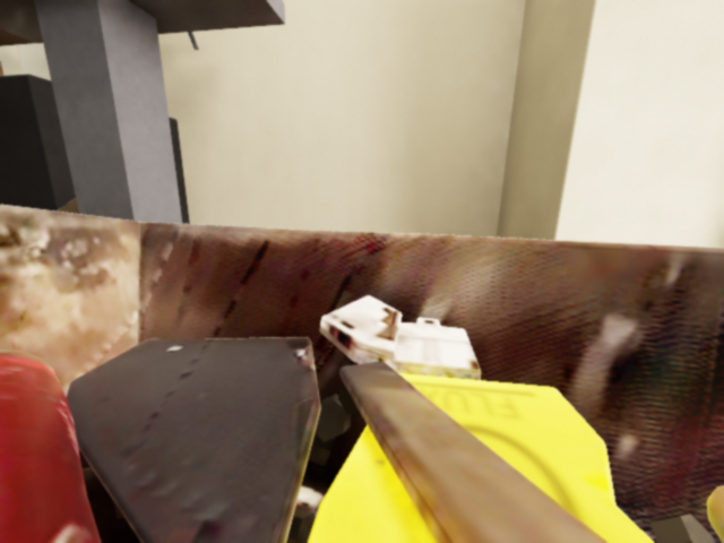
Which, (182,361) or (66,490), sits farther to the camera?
(182,361)

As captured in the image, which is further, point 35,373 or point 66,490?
point 35,373

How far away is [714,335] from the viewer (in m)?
0.076

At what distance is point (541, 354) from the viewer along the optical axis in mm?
86

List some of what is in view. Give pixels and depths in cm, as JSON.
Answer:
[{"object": "flat brown stick", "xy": [474, 506], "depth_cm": 2.5}, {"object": "black angular block", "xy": [240, 438], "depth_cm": 6.2}, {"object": "white connector", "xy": [419, 346], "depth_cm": 7.5}]

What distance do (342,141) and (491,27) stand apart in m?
0.622

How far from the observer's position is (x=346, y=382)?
0.189 ft

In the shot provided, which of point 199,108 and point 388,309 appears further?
point 199,108

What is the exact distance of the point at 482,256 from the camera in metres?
0.089

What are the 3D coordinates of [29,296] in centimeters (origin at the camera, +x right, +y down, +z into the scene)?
(-9.7, 0.7, 9.0)

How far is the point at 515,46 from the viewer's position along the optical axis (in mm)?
1031

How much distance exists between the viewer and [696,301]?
77 mm

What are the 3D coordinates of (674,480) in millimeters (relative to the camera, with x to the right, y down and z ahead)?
(81, 54, 80)

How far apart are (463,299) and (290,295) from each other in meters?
0.057

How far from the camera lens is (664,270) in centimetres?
7.8

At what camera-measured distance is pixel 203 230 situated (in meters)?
0.114

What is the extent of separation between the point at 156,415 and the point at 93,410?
2.0cm

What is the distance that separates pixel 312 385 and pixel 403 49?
1312 mm
